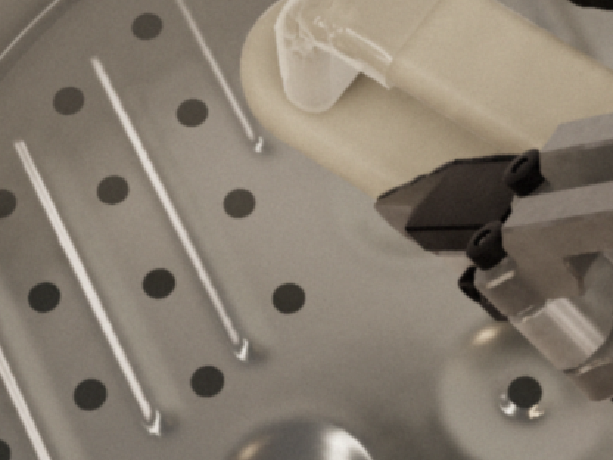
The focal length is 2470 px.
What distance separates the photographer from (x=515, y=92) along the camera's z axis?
381 mm

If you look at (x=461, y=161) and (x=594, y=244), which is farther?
(x=461, y=161)

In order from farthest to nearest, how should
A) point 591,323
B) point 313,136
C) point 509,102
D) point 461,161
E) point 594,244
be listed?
point 313,136 → point 509,102 → point 461,161 → point 591,323 → point 594,244

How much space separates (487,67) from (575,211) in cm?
9.9

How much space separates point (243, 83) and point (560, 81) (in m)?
0.068

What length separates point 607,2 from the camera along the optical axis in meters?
0.390

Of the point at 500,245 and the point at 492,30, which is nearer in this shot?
the point at 500,245

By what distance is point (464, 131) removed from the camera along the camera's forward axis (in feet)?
1.369

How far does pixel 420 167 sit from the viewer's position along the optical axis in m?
0.415

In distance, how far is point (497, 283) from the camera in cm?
30.8

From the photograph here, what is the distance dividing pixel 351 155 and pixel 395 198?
0.167ft

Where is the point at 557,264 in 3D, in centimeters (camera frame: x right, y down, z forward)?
(3.0, 0.4, 29.7)

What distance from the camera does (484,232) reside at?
311 millimetres

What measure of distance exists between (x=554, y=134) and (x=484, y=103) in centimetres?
7.4

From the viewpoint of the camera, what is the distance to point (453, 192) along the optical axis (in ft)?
1.121

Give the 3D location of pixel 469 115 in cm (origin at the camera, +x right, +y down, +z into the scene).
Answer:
(2.5, -1.8, 38.2)

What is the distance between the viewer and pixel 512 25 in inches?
15.20

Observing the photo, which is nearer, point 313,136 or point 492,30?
point 492,30

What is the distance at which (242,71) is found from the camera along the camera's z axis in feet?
1.404

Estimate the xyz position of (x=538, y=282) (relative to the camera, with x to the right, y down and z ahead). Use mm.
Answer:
(29, 6, 304)

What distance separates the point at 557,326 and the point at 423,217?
3.9 cm

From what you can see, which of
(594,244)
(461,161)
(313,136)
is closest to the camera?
(594,244)
